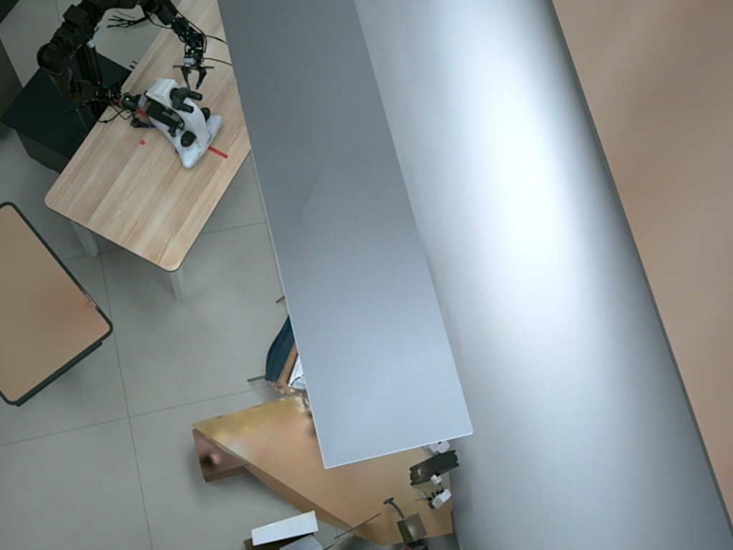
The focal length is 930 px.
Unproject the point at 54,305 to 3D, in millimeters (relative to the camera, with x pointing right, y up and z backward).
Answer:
(-1201, -117, -3558)

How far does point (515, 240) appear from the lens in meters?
2.69

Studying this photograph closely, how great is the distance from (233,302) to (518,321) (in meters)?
1.93

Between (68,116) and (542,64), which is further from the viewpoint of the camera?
(68,116)

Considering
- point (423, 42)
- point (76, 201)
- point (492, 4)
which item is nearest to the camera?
point (492, 4)

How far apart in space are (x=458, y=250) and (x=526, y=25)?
1.10 metres

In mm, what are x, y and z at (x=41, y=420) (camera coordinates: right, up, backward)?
(-1447, -649, -4126)

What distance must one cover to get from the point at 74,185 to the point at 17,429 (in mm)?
1170

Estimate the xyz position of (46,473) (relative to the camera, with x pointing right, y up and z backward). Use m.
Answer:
(-1.403, -0.869, -4.061)

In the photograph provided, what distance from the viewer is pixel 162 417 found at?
4194mm

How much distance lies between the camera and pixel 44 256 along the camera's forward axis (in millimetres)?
3606

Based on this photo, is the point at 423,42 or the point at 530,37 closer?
the point at 530,37

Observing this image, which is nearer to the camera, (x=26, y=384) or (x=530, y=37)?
(x=530, y=37)

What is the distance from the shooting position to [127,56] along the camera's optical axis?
15.478 ft

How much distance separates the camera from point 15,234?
3.62 metres

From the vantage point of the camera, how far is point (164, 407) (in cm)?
420.7

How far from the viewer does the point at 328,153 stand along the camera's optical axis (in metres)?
1.96

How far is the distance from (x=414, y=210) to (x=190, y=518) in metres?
1.68

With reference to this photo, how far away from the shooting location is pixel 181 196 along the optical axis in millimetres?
3763

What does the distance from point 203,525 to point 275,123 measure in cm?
260.0

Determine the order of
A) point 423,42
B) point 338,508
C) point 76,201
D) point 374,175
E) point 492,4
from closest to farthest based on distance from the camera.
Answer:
1. point 374,175
2. point 492,4
3. point 423,42
4. point 76,201
5. point 338,508

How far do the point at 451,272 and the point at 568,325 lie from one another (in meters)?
1.01

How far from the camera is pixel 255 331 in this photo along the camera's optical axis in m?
4.37
